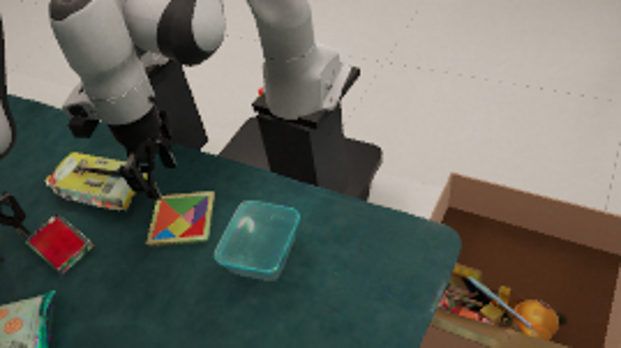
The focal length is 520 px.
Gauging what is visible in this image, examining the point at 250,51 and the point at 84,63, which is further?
the point at 250,51

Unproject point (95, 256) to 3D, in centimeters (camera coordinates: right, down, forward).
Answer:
(-40.9, 15.9, 95.4)

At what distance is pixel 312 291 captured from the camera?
852mm

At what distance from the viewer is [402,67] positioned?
8.055 ft

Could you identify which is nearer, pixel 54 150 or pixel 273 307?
pixel 273 307

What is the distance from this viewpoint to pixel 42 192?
3.587ft

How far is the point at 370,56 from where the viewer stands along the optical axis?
100.34 inches

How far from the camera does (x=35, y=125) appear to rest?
1262 millimetres

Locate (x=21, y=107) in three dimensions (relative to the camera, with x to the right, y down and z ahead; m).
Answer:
(-0.758, -0.174, 1.325)

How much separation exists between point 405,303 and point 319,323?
139 millimetres

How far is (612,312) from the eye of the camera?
1.257 metres

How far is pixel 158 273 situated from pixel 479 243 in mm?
912

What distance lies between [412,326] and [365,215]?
0.229 metres

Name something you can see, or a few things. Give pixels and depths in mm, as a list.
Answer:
- carton [557, 298]: 1313 mm
- red box [51, 243]: 967 mm
- yellow razor package [86, 174]: 1054 mm

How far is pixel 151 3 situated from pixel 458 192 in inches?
42.10

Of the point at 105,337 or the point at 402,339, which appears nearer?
the point at 402,339

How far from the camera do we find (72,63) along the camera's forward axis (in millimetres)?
652

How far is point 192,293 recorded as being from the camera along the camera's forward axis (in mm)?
874
